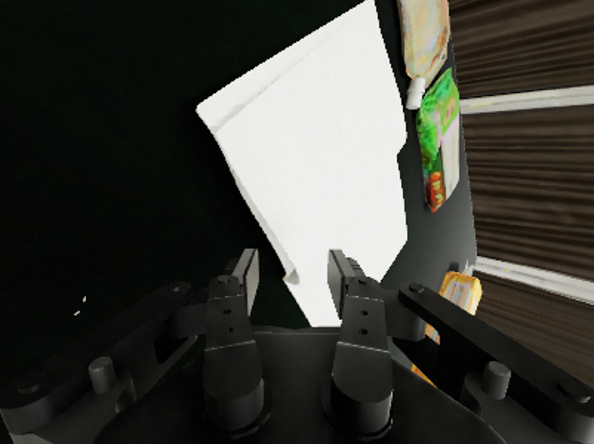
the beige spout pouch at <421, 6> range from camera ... 28 centimetres
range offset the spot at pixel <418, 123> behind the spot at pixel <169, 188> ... 21 centimetres
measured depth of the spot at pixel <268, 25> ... 17 centimetres
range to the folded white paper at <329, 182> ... 21 centimetres
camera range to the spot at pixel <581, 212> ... 82 centimetres
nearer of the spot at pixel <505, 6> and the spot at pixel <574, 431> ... the spot at pixel <574, 431>
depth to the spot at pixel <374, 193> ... 31 centimetres
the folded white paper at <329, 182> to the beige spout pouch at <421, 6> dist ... 21 centimetres
